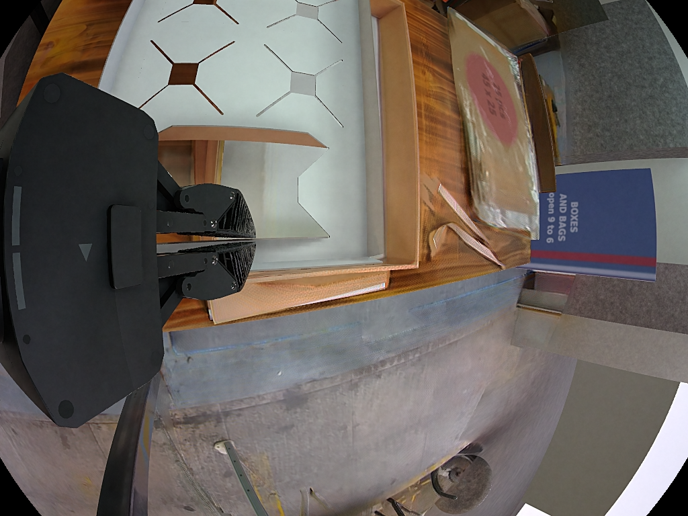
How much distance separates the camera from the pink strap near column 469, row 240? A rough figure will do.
~21 inches

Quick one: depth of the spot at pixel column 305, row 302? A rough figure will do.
~14 inches

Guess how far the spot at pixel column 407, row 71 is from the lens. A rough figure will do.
~14 inches

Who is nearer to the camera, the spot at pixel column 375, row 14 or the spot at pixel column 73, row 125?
the spot at pixel column 73, row 125

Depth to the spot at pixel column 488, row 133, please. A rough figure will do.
~21 inches

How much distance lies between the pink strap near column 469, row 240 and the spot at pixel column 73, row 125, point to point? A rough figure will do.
~23 inches

